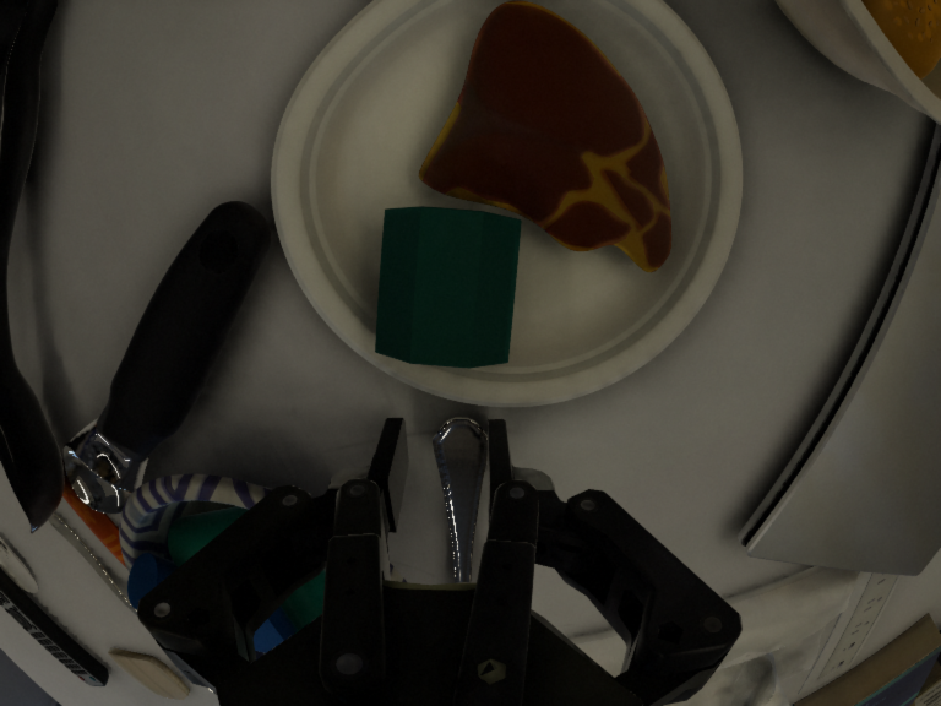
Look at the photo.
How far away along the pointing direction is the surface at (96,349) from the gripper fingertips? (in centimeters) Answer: About 1.1cm along the axis.
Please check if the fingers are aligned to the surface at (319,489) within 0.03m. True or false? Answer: false
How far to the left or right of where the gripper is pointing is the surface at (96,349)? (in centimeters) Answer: Approximately 16.1cm left.
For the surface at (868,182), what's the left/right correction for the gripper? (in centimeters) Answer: Something like 17.6cm right.
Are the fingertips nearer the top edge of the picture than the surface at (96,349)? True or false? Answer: False.
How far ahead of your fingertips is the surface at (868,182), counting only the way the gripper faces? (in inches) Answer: 0.6in in the pointing direction.
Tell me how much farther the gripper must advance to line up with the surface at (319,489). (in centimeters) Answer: Approximately 1.0cm.
